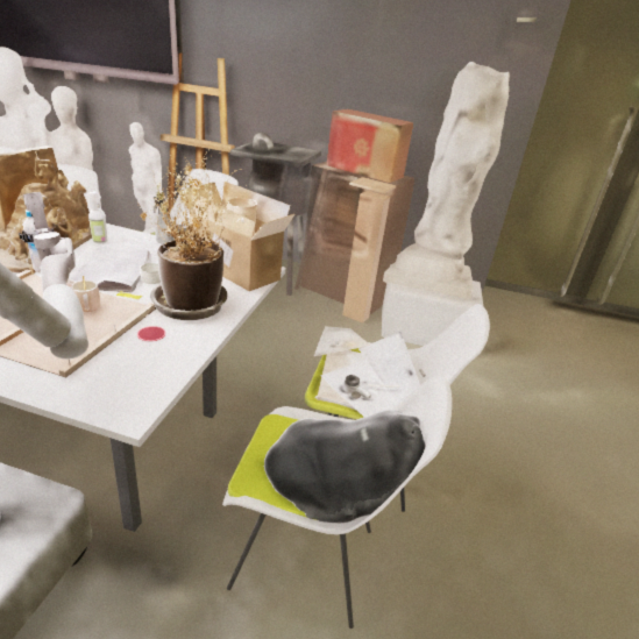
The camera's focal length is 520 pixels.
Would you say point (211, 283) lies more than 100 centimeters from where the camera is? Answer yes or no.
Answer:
yes
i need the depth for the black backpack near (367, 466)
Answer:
142 centimeters
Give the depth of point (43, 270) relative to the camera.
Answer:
135 centimeters
